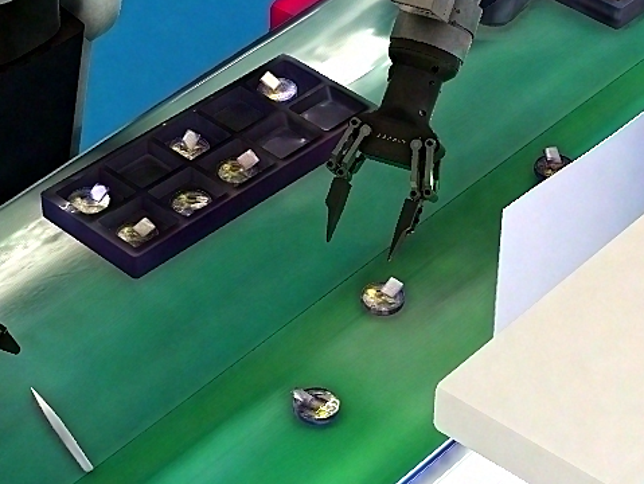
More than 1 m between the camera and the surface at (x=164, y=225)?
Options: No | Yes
Yes
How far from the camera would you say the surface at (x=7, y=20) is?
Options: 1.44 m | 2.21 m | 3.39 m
2.21 m
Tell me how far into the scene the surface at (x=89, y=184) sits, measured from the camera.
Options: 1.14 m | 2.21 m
2.21 m
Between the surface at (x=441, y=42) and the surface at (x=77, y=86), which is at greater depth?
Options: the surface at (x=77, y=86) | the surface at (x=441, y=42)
the surface at (x=77, y=86)
